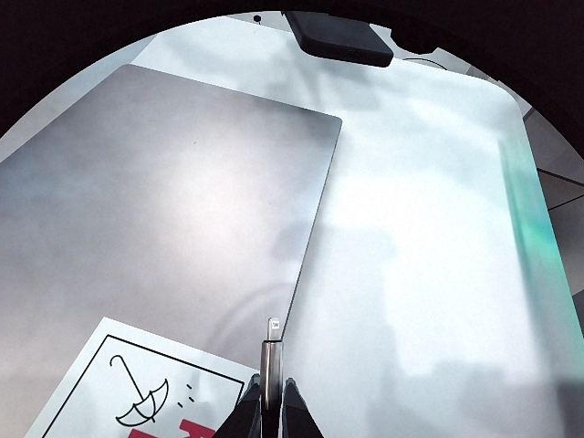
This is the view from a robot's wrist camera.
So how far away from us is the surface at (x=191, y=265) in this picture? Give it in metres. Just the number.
0.178
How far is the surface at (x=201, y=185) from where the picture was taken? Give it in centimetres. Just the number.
21.3
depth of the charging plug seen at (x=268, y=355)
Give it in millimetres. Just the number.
94
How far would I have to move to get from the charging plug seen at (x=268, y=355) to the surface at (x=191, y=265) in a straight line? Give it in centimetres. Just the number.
10.1
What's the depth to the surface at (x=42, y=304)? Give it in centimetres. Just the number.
15.5
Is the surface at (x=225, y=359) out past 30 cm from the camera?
No
